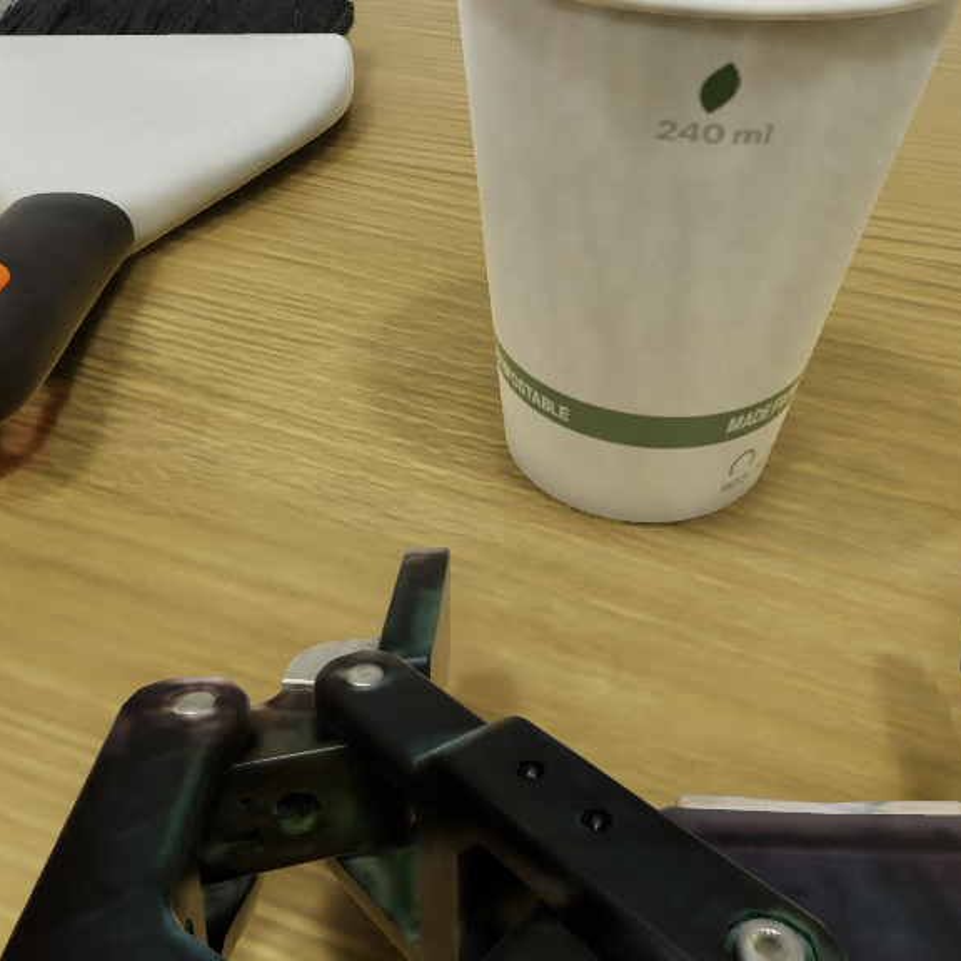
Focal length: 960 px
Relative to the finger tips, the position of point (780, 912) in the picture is lower.
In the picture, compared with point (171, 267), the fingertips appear lower.
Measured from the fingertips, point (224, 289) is 16.9 centimeters away.
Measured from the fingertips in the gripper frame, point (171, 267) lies 13.4 centimeters to the left, 3.5 centimeters up and 13.0 centimeters forward.
